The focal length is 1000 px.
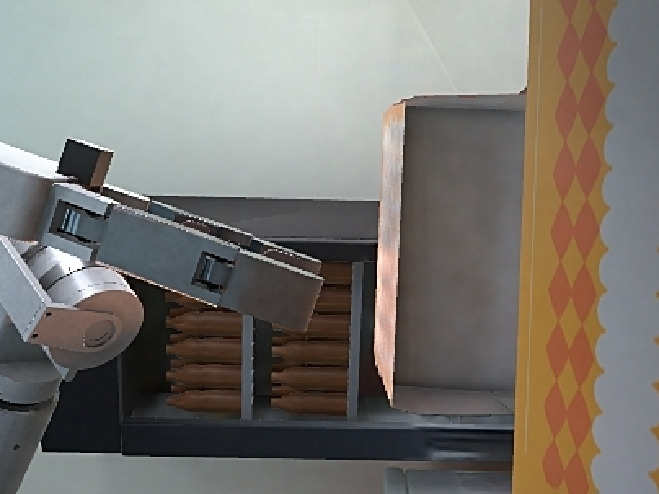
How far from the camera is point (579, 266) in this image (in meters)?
0.143

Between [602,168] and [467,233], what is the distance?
0.474m

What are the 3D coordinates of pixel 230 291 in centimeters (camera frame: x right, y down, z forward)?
(-5.7, 2.5, 57.5)

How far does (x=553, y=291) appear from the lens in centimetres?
15.1

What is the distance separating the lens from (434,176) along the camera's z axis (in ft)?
1.992

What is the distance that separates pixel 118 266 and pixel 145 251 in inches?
0.72

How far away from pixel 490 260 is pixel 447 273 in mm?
27

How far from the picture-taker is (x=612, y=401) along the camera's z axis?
13.1 centimetres

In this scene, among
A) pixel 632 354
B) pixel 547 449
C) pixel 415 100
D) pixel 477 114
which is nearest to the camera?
pixel 632 354

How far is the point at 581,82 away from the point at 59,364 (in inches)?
28.32

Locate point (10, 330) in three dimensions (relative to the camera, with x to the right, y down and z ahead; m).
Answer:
(-0.271, 0.071, 0.851)

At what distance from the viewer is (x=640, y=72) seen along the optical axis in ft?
0.418

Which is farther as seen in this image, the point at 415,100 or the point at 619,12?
the point at 415,100

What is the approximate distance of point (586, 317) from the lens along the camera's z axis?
0.459 ft

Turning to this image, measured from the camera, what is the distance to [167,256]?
57.5cm

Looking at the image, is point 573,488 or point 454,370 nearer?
point 573,488

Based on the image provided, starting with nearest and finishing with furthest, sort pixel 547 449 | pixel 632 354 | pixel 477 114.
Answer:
1. pixel 632 354
2. pixel 547 449
3. pixel 477 114

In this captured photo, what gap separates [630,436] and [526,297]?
0.040 m

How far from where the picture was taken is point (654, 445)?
0.393 feet

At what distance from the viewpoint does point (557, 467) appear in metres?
0.148

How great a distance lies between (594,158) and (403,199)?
1.541 feet

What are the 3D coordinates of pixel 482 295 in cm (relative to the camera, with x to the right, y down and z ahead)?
(9.3, 3.0, 61.0)

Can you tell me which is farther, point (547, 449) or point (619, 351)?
point (547, 449)
